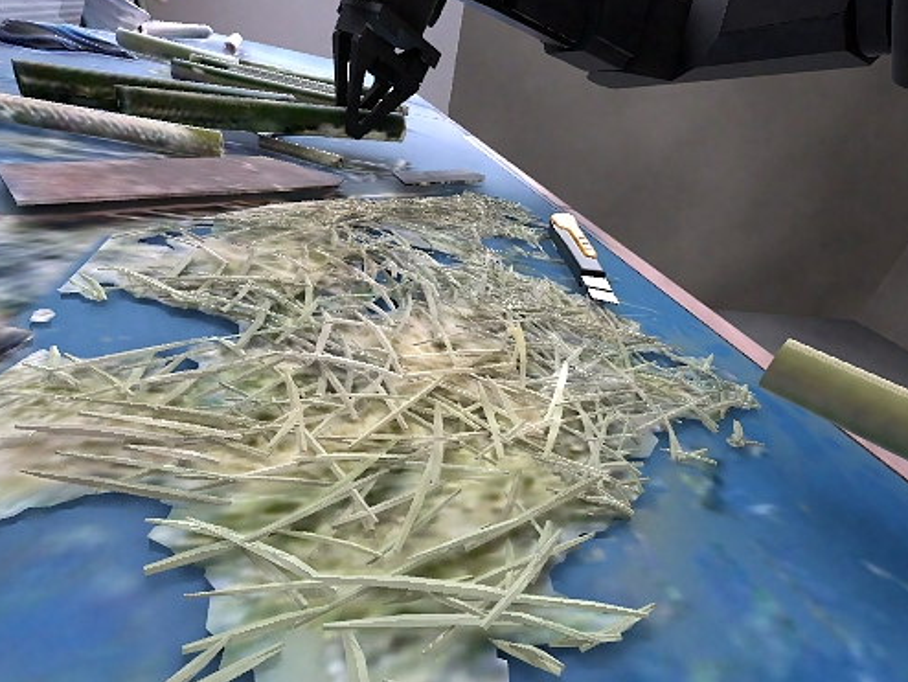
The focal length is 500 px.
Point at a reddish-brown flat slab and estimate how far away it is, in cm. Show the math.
Position in the image: (133, 179)
Endpoints: (5, 184), (330, 172)
Size in pixels = √((330 − 5)² + (184 − 172)²) = 325 px
True size ≈ 19.8 cm
Depth = focal length × true size / size in pixels = 500 × 19.8 / 325 = 30.5 cm
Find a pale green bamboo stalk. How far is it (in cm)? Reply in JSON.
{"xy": [868, 401], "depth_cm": 17.4}
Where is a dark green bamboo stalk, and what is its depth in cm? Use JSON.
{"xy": [302, 120], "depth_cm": 46.3}
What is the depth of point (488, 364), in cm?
22.2
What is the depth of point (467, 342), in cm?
23.4
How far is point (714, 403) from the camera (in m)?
0.233
